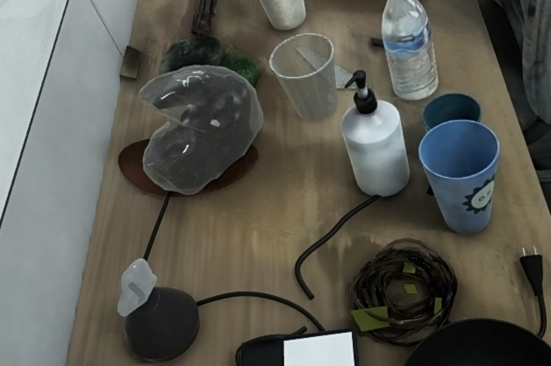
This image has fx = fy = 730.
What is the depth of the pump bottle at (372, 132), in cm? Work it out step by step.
Physical size: about 7.3 cm
Endpoints: (344, 138), (401, 127)
Size in pixels = sqrt((401 - 344)^2 + (138 - 127)^2) = 58 px
Depth = focal length * physical size / size in pixels = 730 * 7.3 / 58 = 91.9 cm
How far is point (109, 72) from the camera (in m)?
1.269
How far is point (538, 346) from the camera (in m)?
0.743
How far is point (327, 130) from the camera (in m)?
1.086
